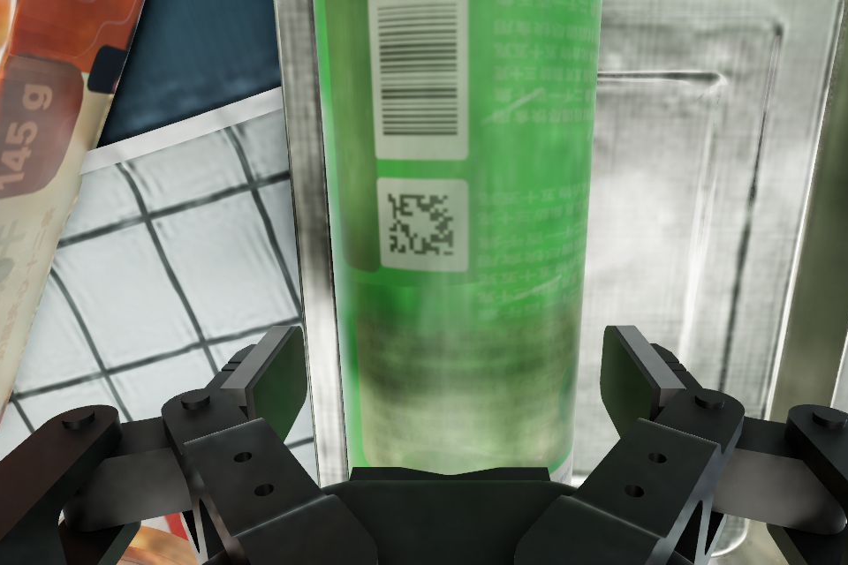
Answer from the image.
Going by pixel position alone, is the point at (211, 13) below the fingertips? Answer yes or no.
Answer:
No.
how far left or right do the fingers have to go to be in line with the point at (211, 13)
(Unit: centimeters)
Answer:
Left: 7.3 cm.
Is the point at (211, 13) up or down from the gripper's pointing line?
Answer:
Up.
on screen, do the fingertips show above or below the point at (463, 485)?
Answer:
Above.
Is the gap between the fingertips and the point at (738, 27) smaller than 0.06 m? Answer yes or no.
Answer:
No.
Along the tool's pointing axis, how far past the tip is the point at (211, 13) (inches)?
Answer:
About 1.7 in.
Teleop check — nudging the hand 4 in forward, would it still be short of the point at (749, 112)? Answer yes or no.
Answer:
No.
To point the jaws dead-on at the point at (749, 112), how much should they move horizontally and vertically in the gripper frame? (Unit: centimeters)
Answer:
Right: 8.9 cm, then up: 6.3 cm.
